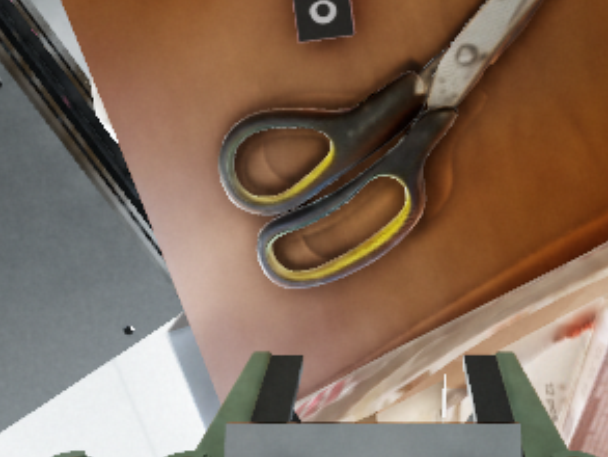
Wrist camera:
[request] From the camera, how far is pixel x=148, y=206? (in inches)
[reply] 14.4 in
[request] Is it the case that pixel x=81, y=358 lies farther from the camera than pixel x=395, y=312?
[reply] Yes
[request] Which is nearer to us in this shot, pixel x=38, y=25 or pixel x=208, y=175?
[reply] Pixel x=208, y=175
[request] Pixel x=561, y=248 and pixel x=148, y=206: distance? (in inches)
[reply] 7.0 in
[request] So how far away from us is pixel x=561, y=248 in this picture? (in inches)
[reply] 13.5 in
